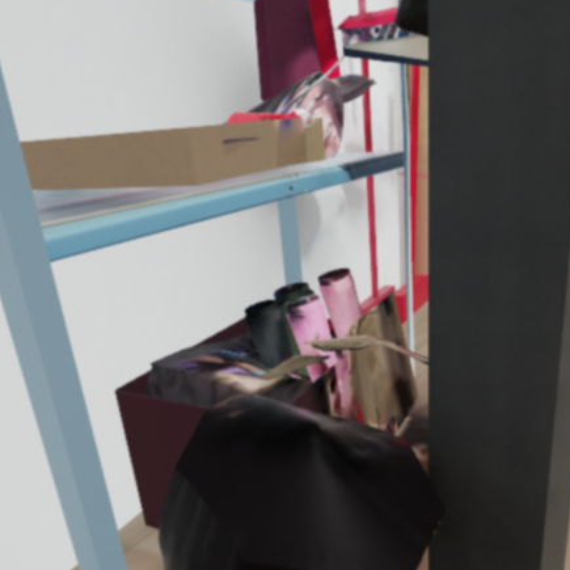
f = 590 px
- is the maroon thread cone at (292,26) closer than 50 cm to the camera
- no
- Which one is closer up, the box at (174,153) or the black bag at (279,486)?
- the black bag
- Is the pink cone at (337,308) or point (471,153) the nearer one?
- point (471,153)
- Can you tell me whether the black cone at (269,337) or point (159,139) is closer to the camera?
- point (159,139)
